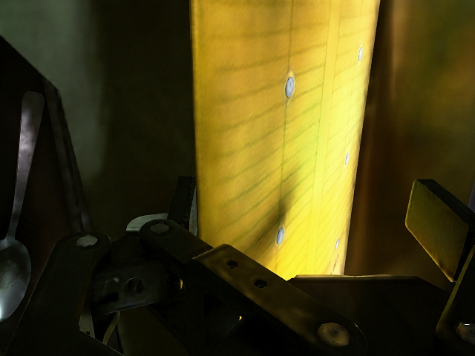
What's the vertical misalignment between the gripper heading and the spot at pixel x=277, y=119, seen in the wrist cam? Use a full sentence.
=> From the hand camera's perspective, the spot at pixel x=277, y=119 is offset from the gripper centerline by 2.6 centimetres up.
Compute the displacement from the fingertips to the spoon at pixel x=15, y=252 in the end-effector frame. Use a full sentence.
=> In the tool frame, the spoon is offset from the fingertips by 18.2 centimetres left, 9.2 centimetres down and 9.4 centimetres forward.
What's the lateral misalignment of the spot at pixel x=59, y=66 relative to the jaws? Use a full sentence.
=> Laterally, the spot at pixel x=59, y=66 lies away from the gripper tips by 10.0 centimetres left.
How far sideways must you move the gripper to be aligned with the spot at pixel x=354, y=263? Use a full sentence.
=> I need to move sideways to line up with the spot at pixel x=354, y=263, and the move is 9.1 centimetres right.
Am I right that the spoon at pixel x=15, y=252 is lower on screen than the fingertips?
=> Yes.
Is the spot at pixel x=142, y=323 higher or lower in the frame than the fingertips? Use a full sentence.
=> In the frame, the spot at pixel x=142, y=323 appears lower than the fingertips.
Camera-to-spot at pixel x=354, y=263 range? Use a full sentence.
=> Relative to the camera, the spot at pixel x=354, y=263 sits at a depth of 38.6 centimetres.
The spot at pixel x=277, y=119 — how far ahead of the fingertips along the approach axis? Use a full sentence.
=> Measured along the approach axis, the fingertips are short of the spot at pixel x=277, y=119 by 1.2 centimetres.
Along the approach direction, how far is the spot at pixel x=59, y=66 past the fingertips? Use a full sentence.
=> The gripper's remaining advance to be level with the spot at pixel x=59, y=66 is 2.1 centimetres.
